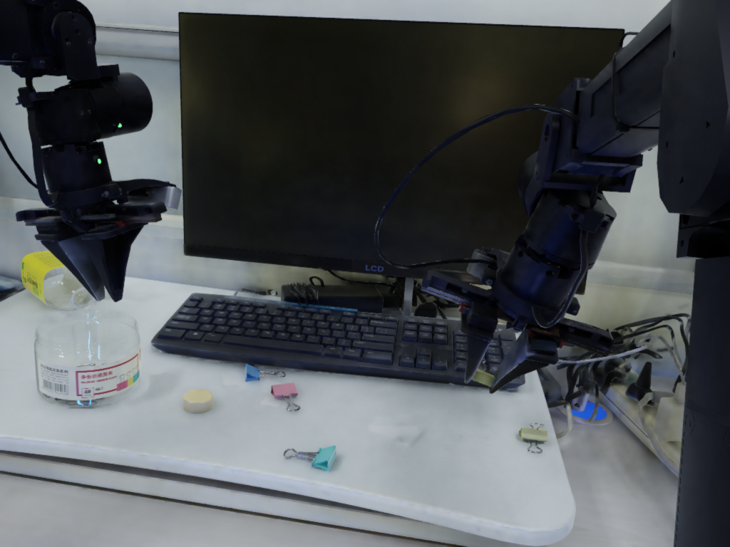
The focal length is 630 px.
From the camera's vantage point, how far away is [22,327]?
79.2cm

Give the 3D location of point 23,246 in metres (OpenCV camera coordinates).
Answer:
(-0.553, -0.044, 1.023)

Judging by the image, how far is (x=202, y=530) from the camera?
56.4 cm

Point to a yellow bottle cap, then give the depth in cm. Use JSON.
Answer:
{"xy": [194, 399], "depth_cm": 63.7}

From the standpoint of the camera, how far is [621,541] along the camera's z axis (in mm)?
590

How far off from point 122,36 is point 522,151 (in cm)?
58.6

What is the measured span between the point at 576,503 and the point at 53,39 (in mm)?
655

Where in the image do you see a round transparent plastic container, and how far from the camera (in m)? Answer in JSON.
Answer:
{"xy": [65, 342], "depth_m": 0.687}

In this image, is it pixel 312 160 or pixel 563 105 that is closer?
pixel 563 105

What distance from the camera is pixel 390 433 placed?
2.056 feet

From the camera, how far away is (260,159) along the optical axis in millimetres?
836

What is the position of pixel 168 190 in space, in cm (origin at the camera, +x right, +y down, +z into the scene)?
(-20.7, -8.7, 66.6)

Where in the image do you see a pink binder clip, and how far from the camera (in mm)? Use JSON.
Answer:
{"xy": [281, 389], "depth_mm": 680}

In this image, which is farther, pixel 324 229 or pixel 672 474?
pixel 324 229

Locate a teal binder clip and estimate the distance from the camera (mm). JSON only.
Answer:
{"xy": [323, 459], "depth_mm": 560}

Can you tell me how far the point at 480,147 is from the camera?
2.573ft

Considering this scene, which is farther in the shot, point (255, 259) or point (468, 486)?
point (255, 259)

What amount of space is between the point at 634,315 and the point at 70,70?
2.573 ft

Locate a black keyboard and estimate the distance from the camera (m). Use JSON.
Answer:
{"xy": [320, 337], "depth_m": 0.781}

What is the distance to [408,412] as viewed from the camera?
2.190 feet

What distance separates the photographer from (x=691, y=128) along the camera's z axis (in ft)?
0.726

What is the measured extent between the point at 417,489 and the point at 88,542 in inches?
11.19
